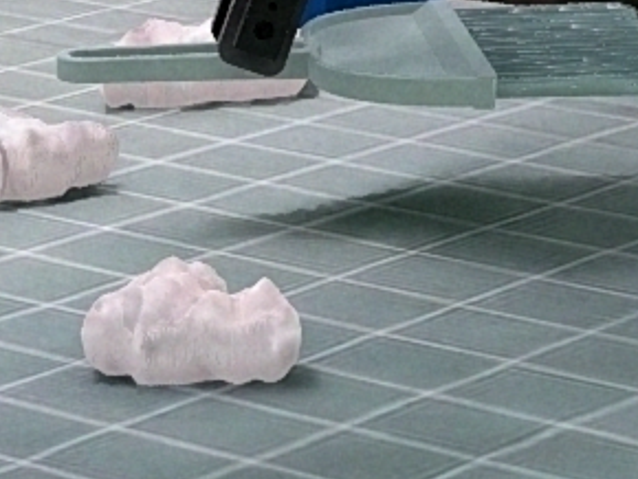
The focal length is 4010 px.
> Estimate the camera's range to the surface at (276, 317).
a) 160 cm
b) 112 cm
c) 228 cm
b) 112 cm
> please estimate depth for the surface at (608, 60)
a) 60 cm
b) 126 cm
b) 126 cm
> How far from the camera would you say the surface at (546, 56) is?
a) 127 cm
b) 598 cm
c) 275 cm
a) 127 cm
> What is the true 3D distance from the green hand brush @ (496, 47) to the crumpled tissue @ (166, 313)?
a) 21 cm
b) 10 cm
a) 21 cm
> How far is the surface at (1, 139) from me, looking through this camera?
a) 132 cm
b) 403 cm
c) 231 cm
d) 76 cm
a) 132 cm
